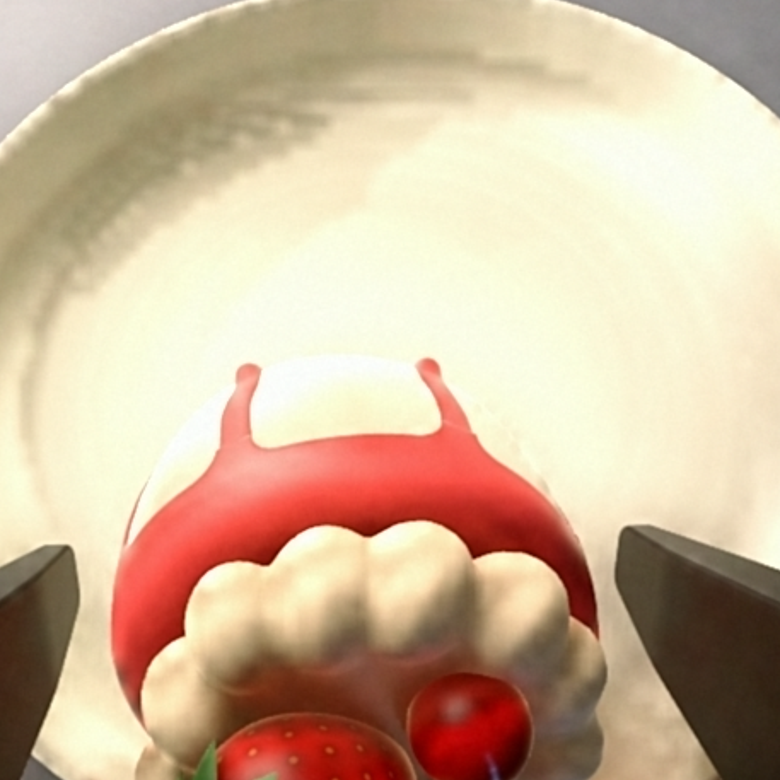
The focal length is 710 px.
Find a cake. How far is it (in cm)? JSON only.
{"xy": [360, 615], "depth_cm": 7.0}
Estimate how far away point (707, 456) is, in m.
0.146
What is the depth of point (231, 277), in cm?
17.8
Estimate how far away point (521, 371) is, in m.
0.160
